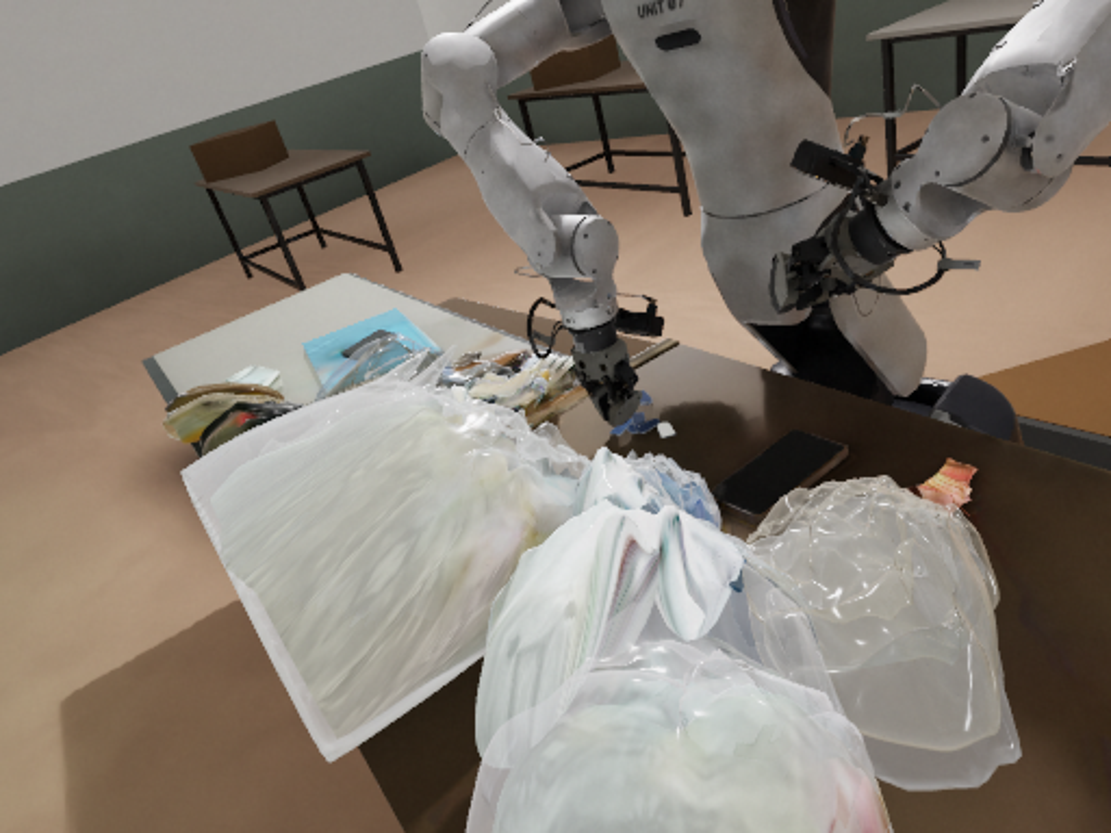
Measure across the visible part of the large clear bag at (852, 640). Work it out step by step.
Real size ≈ 17.3 cm
Edge pixels: (768, 652), (995, 621)
Size in pixels = √((995 − 768)² + (652 − 621)²) = 229 px
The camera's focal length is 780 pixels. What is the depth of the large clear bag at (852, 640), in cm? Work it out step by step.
Depth = focal length × real size ÷ size in pixels = 780 × 17.3 ÷ 229 = 58.9 cm
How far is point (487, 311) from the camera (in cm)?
237.3
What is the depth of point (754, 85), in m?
1.02
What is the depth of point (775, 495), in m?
0.86
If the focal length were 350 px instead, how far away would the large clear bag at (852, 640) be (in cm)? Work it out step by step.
Depth = focal length × real size ÷ size in pixels = 350 × 17.3 ÷ 229 = 26.4 cm
